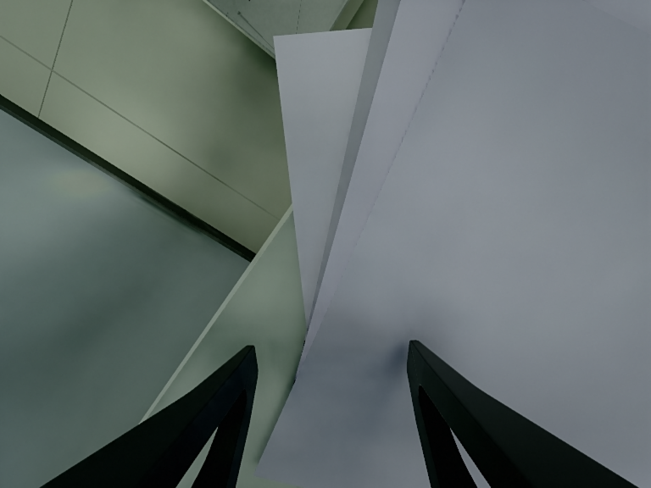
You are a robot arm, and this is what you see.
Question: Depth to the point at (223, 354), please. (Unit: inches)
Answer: About 4.9 inches

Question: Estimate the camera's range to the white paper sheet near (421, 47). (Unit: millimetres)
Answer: About 75 millimetres

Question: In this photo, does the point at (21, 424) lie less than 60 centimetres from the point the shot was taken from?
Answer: Yes

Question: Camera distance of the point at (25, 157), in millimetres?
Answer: About 673 millimetres

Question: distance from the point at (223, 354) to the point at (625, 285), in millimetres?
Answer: About 149 millimetres

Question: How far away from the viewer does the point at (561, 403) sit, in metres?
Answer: About 0.122 metres

